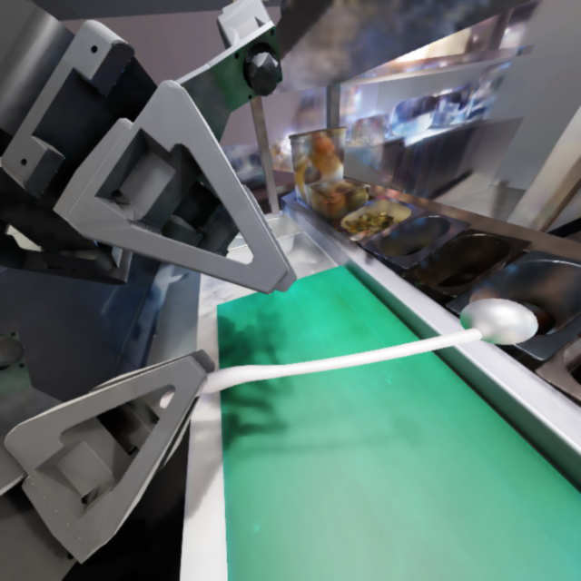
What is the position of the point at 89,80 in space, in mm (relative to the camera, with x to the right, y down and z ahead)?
(-67, -70, 62)

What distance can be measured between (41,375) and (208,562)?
1.27m

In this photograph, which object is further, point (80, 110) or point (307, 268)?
point (307, 268)

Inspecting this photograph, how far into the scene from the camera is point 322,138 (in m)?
0.56

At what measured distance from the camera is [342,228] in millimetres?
484

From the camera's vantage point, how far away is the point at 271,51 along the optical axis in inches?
4.06

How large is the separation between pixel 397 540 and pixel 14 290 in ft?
5.02

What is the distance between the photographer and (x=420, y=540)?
15.2 cm

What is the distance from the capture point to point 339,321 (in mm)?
325

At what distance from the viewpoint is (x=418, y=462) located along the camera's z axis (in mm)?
186

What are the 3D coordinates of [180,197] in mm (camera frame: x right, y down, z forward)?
(-50, -42, 84)

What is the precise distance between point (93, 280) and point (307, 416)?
0.43 metres

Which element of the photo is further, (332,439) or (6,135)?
(332,439)

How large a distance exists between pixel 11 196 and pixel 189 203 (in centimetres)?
12.5

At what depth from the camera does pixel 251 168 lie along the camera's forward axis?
4.026 feet

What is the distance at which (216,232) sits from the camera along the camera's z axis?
0.451ft
